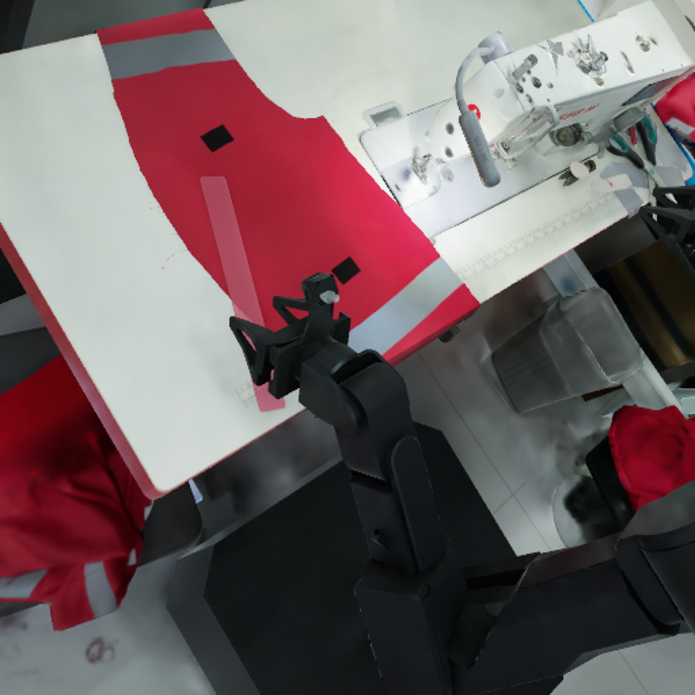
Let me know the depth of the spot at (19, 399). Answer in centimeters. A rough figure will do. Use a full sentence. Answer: The z-distance from the camera to the spot at (19, 399) is 122 centimeters.
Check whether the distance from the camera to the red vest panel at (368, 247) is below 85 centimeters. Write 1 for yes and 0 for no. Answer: 0
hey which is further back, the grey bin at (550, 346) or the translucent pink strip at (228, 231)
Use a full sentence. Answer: In this photo, of the grey bin at (550, 346) and the translucent pink strip at (228, 231), the more distant one is the grey bin.
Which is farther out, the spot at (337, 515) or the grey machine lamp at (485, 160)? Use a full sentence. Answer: Comparing how far the spot at (337, 515) and the grey machine lamp at (485, 160) are from the camera, the farther is the spot at (337, 515).
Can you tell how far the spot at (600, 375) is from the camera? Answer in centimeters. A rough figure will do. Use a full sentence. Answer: The spot at (600, 375) is at a depth of 193 centimeters.
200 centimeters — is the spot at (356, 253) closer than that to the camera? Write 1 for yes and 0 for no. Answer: 1
